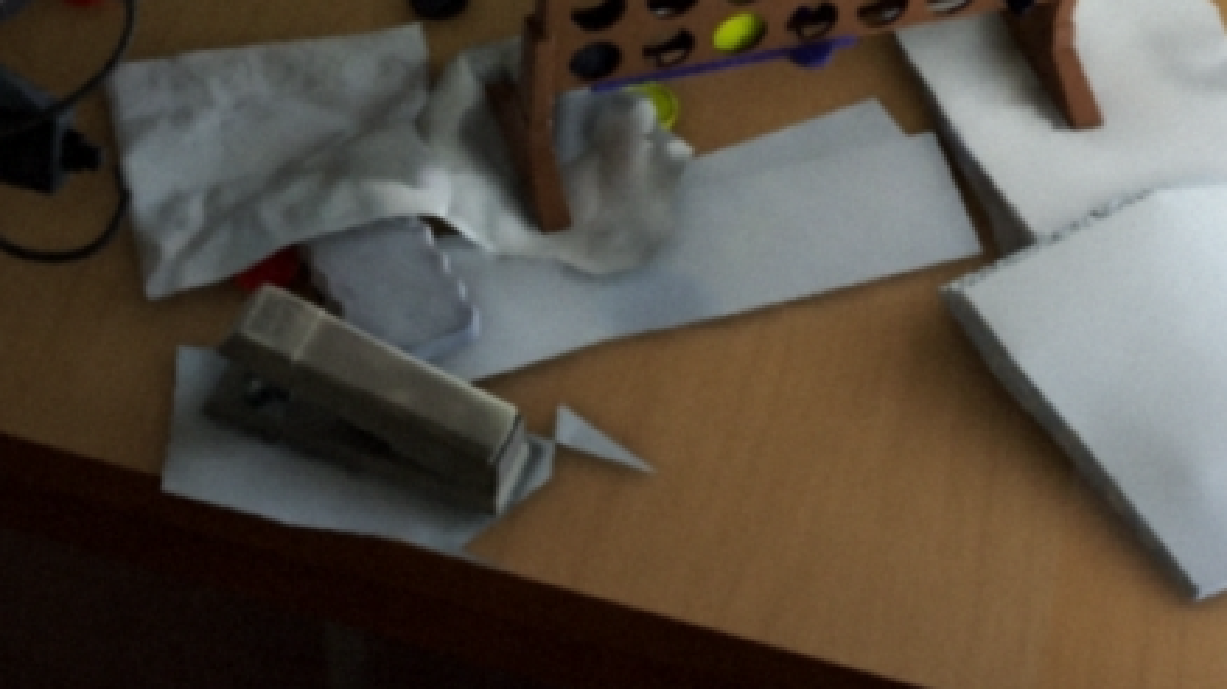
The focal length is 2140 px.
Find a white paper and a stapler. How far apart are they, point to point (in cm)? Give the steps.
White paper: at (231, 191), depth ≈ 100.9 cm
Stapler: at (376, 421), depth ≈ 88.2 cm
Offset across the image ≈ 11.8 cm
Depth offset = 100.9 − 88.2 = 12.7 cm
Straight-line distance = √(offset across the image² + depth offset²) = √(11.8² + 12.7²) = 17.3 cm
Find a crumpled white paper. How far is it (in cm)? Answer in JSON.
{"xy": [642, 155], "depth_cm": 99.8}
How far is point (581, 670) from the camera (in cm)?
94.5
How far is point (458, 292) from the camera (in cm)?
94.7
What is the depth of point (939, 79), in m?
1.04
